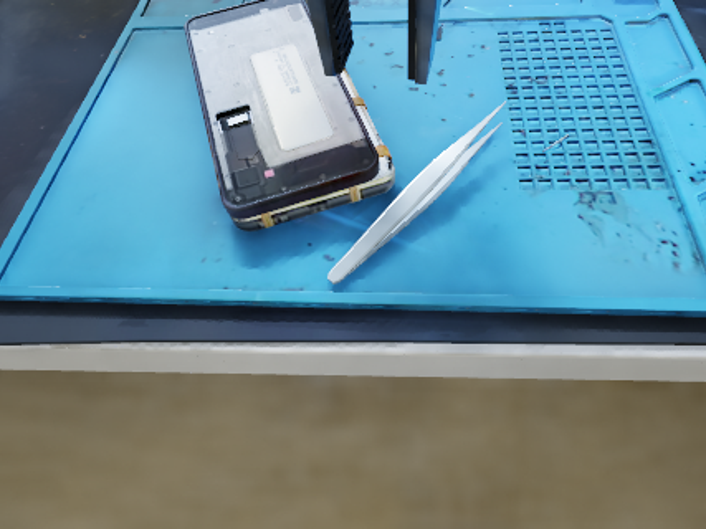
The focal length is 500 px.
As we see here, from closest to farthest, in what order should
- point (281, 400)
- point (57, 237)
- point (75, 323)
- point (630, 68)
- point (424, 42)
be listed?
point (424, 42) → point (75, 323) → point (57, 237) → point (630, 68) → point (281, 400)

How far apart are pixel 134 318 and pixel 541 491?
32.81 inches

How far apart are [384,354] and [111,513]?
2.993ft

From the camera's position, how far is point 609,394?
91.1 centimetres

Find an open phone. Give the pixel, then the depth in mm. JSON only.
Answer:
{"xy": [281, 90], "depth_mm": 246}

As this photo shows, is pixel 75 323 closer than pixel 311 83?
Yes

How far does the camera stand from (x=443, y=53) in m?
0.28

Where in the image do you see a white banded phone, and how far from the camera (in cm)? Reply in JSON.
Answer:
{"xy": [389, 169], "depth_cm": 22.1}

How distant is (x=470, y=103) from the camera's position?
0.26 meters

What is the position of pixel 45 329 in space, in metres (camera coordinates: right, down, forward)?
(-0.126, 0.027, 0.209)

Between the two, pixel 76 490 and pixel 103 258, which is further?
pixel 76 490

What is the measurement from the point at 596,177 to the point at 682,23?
0.13 m

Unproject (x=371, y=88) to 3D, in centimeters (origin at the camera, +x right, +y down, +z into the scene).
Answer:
(1.0, -9.5, 26.9)

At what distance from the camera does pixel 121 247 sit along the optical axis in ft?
0.74

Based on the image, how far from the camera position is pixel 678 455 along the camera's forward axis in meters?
0.84

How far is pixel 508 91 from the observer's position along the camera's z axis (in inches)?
10.23

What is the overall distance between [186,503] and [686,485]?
0.86m

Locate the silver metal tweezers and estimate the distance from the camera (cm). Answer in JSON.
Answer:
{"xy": [386, 223], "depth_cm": 20.9}

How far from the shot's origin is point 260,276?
20.9 centimetres

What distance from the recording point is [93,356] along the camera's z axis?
0.688ft
